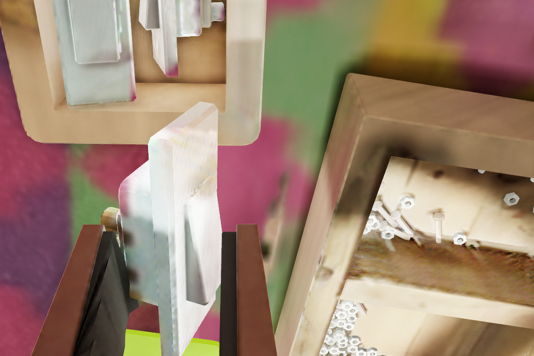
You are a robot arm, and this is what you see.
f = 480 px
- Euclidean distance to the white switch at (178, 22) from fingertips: 0.087m
